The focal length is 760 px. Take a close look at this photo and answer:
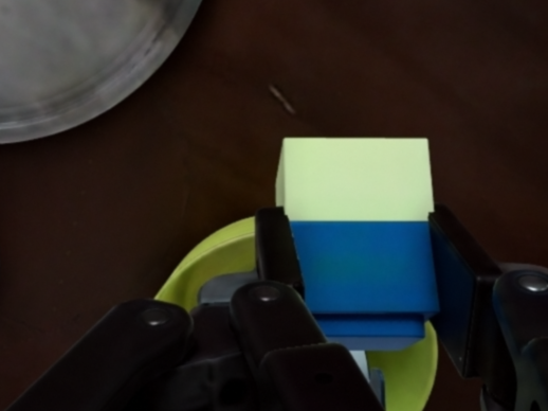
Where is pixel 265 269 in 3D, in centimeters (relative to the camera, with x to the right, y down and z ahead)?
(-0.2, 1.2, 14.1)

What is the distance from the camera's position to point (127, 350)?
4.34 inches

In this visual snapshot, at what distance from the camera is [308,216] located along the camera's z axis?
0.528 ft

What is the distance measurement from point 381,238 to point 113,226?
189 millimetres

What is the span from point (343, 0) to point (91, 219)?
0.458 feet

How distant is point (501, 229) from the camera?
341 millimetres

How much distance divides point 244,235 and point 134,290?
0.084 metres

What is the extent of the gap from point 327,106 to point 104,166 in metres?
0.097

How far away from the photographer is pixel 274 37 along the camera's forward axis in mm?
300

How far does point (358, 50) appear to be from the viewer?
1.001ft

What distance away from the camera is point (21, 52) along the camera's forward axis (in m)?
0.285

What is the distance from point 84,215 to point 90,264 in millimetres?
23

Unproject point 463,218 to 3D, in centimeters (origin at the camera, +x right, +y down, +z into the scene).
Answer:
(8.3, 0.6, 33.8)

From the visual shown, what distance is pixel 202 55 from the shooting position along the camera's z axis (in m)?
0.301

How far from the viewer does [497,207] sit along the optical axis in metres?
0.337

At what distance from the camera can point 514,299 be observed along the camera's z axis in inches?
4.88

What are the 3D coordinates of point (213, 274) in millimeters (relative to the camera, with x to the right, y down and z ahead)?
(-27, 30, 334)
